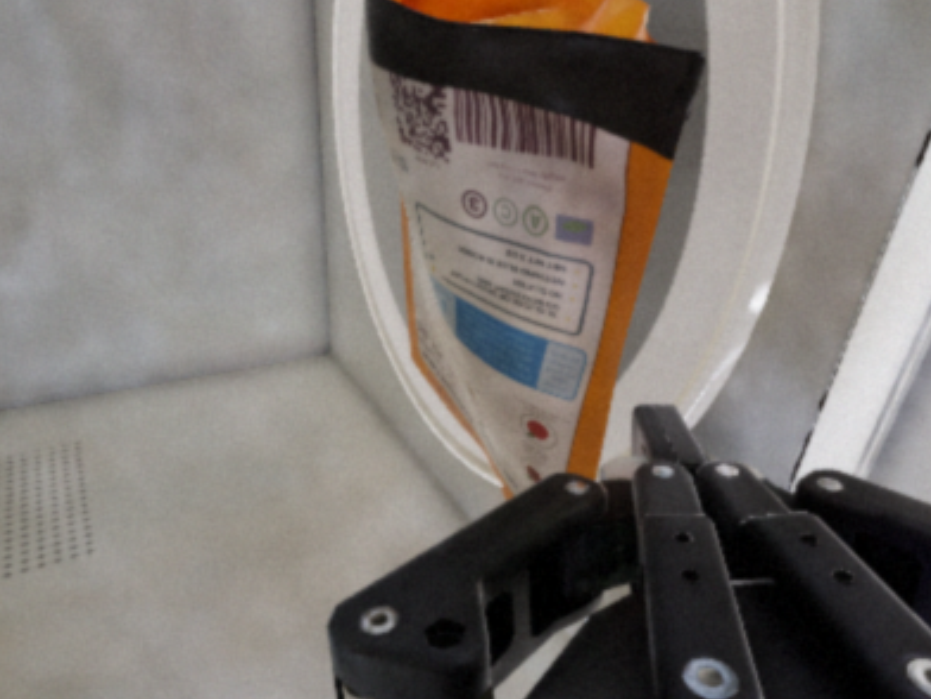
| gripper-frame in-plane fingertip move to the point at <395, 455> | left 10.9 cm, then down 8.2 cm |
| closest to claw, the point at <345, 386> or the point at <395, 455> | the point at <395, 455> |
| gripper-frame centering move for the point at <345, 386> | left 15.5 cm, then down 6.6 cm |
